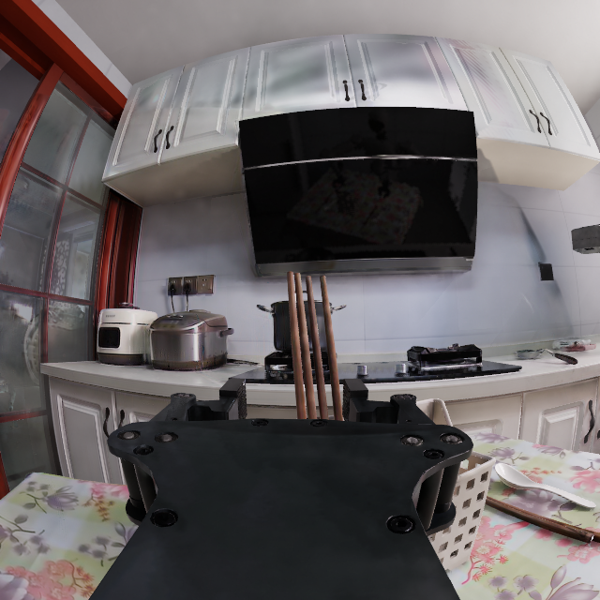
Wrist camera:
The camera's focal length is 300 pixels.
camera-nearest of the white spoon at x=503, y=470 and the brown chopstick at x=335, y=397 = the brown chopstick
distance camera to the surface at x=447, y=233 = 43 in
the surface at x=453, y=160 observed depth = 38 in
